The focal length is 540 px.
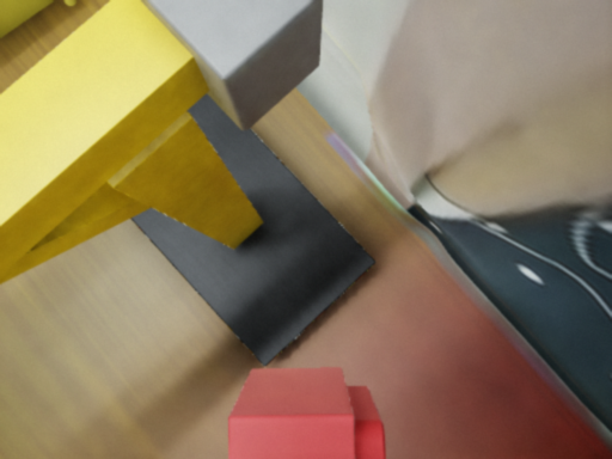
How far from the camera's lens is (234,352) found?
337 millimetres

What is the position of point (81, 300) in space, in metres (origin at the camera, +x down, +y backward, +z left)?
(0.045, -0.340, 0.142)

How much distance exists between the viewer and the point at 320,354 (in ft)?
1.10

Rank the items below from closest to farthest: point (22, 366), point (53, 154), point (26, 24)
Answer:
point (53, 154), point (22, 366), point (26, 24)

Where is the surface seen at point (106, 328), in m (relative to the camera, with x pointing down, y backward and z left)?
(0.062, -0.338, 0.125)

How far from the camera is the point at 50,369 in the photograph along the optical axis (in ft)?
1.10

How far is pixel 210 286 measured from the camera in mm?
317

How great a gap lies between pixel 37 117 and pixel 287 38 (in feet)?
0.17

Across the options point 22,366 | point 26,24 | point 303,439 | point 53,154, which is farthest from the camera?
point 26,24

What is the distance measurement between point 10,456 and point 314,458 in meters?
0.33

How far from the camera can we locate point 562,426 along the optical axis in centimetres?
33.1

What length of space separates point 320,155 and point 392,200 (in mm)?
55

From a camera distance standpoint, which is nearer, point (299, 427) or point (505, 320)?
point (299, 427)

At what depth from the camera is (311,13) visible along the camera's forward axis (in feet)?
0.34

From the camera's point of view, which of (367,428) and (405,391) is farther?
(405,391)

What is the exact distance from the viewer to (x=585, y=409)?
0.33 meters

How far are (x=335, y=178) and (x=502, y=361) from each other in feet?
0.51

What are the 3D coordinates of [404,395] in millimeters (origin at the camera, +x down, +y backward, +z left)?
(103, -334, -61)

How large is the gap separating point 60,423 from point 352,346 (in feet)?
0.61

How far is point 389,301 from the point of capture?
1.114 ft

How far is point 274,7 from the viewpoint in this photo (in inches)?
3.90

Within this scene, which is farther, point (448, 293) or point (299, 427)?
point (448, 293)

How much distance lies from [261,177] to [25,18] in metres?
0.20
